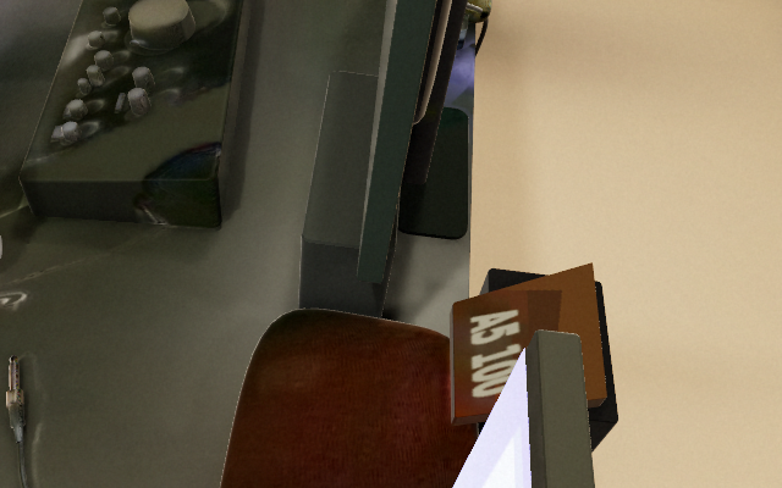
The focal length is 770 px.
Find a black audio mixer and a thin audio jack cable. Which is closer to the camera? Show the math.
Black audio mixer: pixel (175, 125), depth ≈ 61.7 cm
Thin audio jack cable: pixel (18, 410), depth ≈ 51.0 cm
Depths: 51.0 < 61.7
Closer to the camera: thin audio jack cable
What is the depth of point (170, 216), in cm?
61.4
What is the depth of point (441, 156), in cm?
70.4
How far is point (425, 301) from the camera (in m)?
0.61
